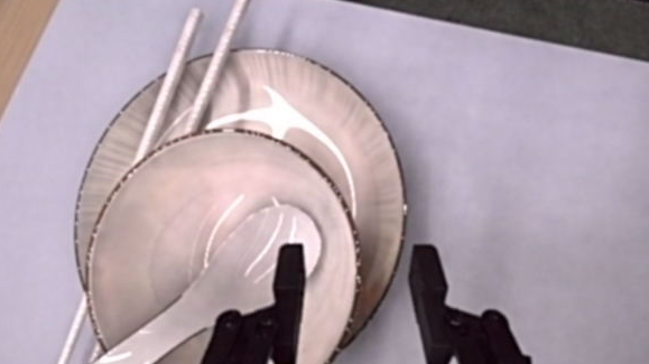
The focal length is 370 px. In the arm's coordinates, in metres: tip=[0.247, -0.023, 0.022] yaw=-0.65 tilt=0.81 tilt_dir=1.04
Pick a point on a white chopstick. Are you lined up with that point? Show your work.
White chopstick: pixel (144, 148)
Going straight down, the gripper lands at: (362, 266)
Offset right in the image ≈ -0.120 m
Offset up in the image ≈ 0.060 m
Image right, in the arm's axes = (cos(yaw), sin(yaw)) = (cos(-0.65), sin(-0.65)) = (0.796, -0.605)
Image up, in the arm's axes = (-sin(yaw), cos(yaw)) = (0.605, 0.796)
Move = offset right * image right + offset up * image up = -0.120 * (0.796, -0.605) + 0.060 * (0.605, 0.796) = (-0.059, 0.120) m
Goal = tip + move = (0.247, -0.023) + (-0.059, 0.120) = (0.188, 0.097) m
Length of the move = sqrt((-0.059)^2 + 0.120^2) = 0.134 m
Lined up (within 0.02 m)? 0.134 >= 0.02, so no
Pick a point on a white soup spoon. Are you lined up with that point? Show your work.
White soup spoon: pixel (249, 276)
Going straight down, the gripper lands at: (362, 266)
Offset right in the image ≈ -0.062 m
Offset up in the image ≈ -0.007 m
Image right, in the arm's axes = (cos(yaw), sin(yaw)) = (cos(-0.65), sin(-0.65)) = (0.796, -0.605)
Image up, in the arm's axes = (-sin(yaw), cos(yaw)) = (0.605, 0.796)
Move = offset right * image right + offset up * image up = -0.062 * (0.796, -0.605) + (-0.007) * (0.605, 0.796) = (-0.054, 0.032) m
Goal = tip + move = (0.247, -0.023) + (-0.054, 0.032) = (0.193, 0.009) m
Length of the move = sqrt((-0.054)^2 + 0.032^2) = 0.063 m
Lined up (within 0.02 m)? 0.063 >= 0.02, so no
